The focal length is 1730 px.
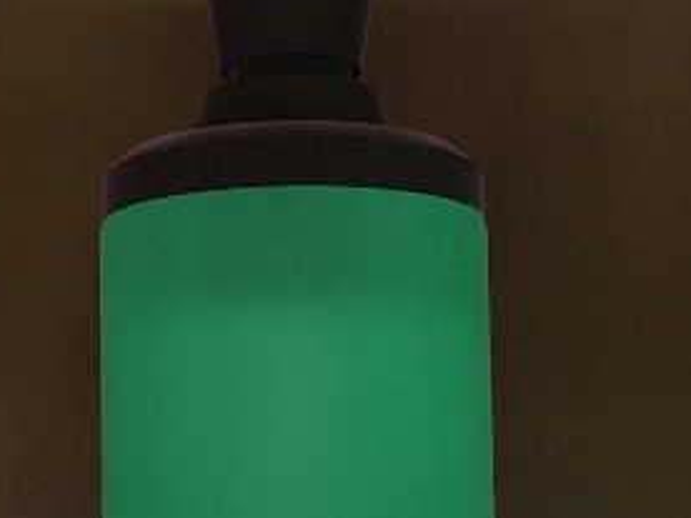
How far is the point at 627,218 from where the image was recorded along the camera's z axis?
214mm

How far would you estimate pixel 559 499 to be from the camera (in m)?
0.204

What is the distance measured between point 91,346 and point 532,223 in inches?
2.20

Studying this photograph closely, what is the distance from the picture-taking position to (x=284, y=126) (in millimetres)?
121

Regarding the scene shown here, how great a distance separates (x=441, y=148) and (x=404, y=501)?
0.026 m

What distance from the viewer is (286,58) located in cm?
13.1

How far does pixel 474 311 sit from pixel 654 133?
9.8 cm

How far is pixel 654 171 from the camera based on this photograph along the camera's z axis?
216 mm

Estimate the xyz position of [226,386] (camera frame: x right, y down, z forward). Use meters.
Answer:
(-0.008, 0.009, 0.117)

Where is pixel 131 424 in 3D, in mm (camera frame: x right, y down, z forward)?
(-15, 12, 121)

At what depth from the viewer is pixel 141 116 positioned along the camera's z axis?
216 millimetres

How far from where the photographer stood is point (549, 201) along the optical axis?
0.703 feet

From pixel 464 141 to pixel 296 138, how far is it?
99 millimetres

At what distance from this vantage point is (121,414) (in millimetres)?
123

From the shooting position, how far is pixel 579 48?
0.220m

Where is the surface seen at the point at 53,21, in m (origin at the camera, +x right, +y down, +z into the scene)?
(-0.037, -0.030, 0.219)
